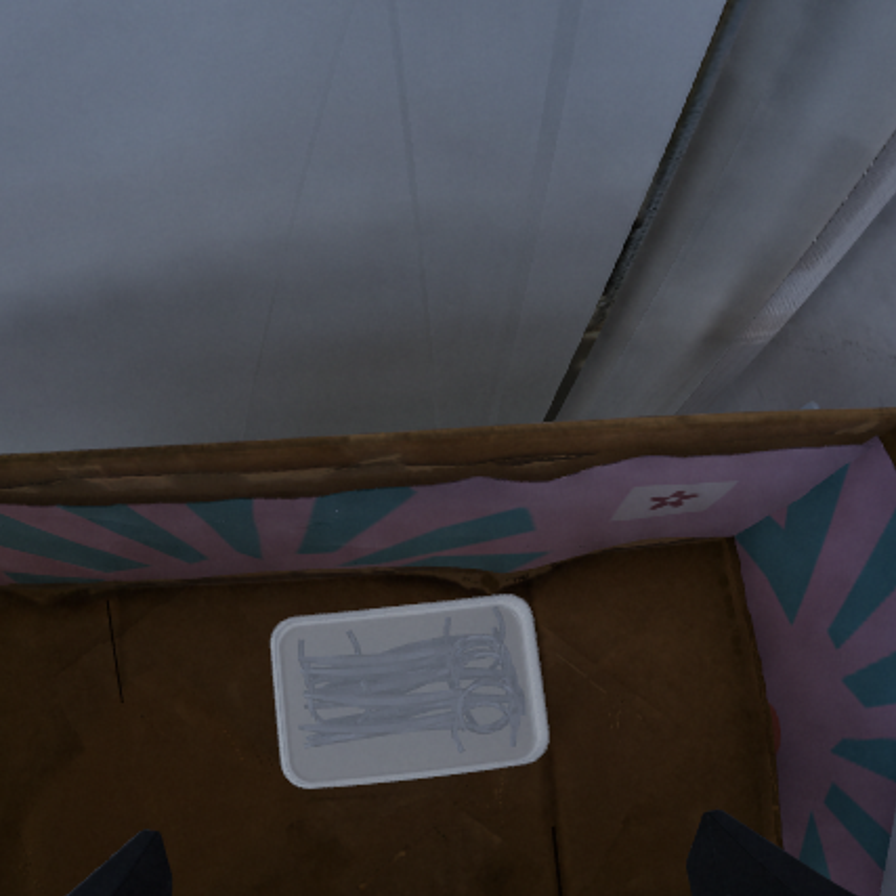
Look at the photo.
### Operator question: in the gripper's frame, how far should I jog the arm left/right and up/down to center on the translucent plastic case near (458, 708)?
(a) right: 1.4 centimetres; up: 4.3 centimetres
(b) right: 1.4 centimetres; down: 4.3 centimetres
(b)

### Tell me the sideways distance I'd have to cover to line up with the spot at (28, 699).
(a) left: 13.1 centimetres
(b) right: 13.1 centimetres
(a)

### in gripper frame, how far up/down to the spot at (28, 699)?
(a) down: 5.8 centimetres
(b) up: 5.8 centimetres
(a)

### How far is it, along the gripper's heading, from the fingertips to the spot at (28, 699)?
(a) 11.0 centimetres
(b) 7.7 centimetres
(a)

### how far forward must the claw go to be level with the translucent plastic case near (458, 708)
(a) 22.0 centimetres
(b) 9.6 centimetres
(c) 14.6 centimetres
(b)

